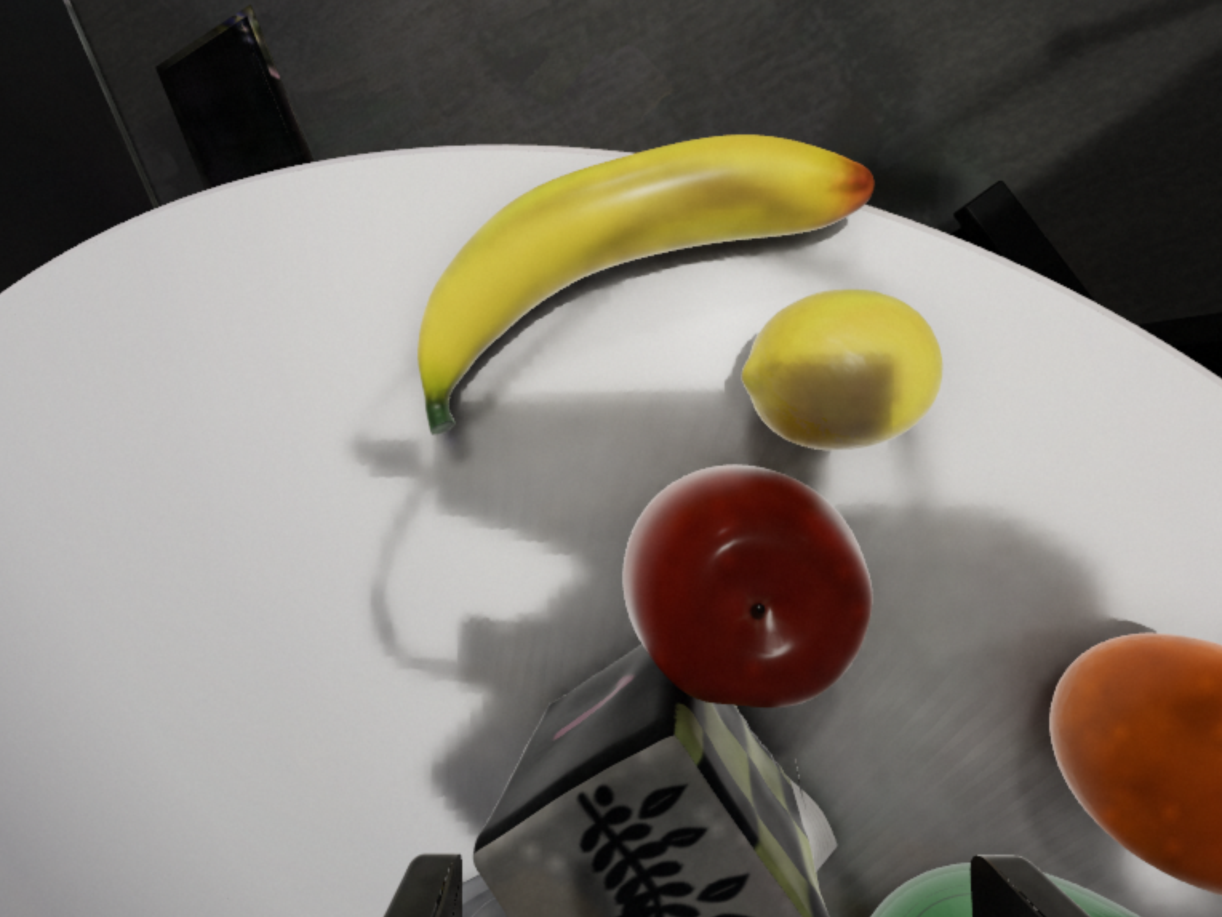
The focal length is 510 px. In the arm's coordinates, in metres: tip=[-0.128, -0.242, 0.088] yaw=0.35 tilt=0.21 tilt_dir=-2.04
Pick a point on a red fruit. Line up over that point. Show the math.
Red fruit: at (776, 615)
Where the gripper would land: (691, 668)
Gap right in the image ≈ 0.023 m
Gap up in the image ≈ 0.016 m
Image right, in the arm's axes = (cos(yaw), sin(yaw)) = (cos(0.35), sin(0.35)) = (0.939, 0.343)
Image up, in the arm's axes = (-sin(yaw), cos(yaw)) = (-0.343, 0.939)
Move = gap right × image right + gap up × image up = 0.023 × (0.939, 0.343) + 0.016 × (-0.343, 0.939) = (0.016, 0.023) m
New position = tip + move = (-0.128, -0.242) + (0.016, 0.023) = (-0.112, -0.219) m
Length of the move = √(0.016² + 0.023²) = 0.028 m
Lined up before moving (within 0.02 m)? 0.028 ≥ 0.02, so no
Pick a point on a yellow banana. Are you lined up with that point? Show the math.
Yellow banana: at (701, 181)
Where the gripper would land: (691, 668)
Gap right in the image ≈ 0.003 m
Gap up in the image ≈ 0.145 m
Image right, in the arm's axes = (cos(yaw), sin(yaw)) = (cos(0.35), sin(0.35)) = (0.939, 0.343)
Image up, in the arm's axes = (-sin(yaw), cos(yaw)) = (-0.343, 0.939)
Move = gap right × image right + gap up × image up = 0.003 × (0.939, 0.343) + 0.145 × (-0.343, 0.939) = (-0.047, 0.137) m
New position = tip + move = (-0.128, -0.242) + (-0.047, 0.137) = (-0.175, -0.105) m
Length of the move = √((-0.047)² + 0.137²) = 0.145 m
Lined up (within 0.02 m)? 0.145 ≥ 0.02, so no
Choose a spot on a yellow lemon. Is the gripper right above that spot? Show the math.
Yellow lemon: at (870, 346)
Where the gripper would land: (691, 668)
Gap right in the image ≈ 0.050 m
Gap up in the image ≈ 0.090 m
Image right, in the arm's axes = (cos(yaw), sin(yaw)) = (cos(0.35), sin(0.35)) = (0.939, 0.343)
Image up, in the arm's axes = (-sin(yaw), cos(yaw)) = (-0.343, 0.939)
Move = gap right × image right + gap up × image up = 0.050 × (0.939, 0.343) + 0.090 × (-0.343, 0.939) = (0.016, 0.102) m
New position = tip + move = (-0.128, -0.242) + (0.016, 0.102) = (-0.112, -0.140) m
Length of the move = √(0.016² + 0.102²) = 0.103 m
Lined up (within 0.02 m)? 0.103 ≥ 0.02, so no
